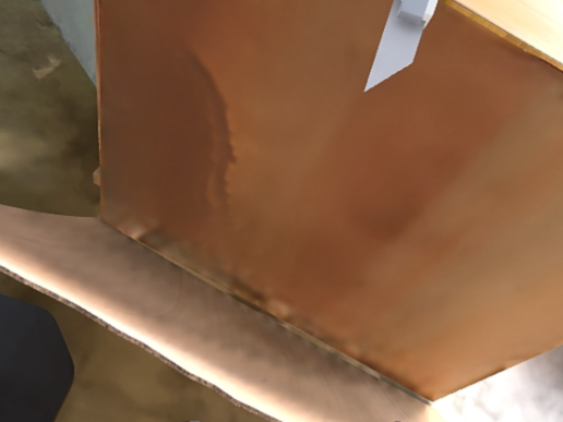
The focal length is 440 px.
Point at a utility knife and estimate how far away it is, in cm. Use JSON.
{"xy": [418, 1], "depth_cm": 15.9}
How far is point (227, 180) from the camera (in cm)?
92.3
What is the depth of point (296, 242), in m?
0.986
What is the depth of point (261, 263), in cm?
109.7
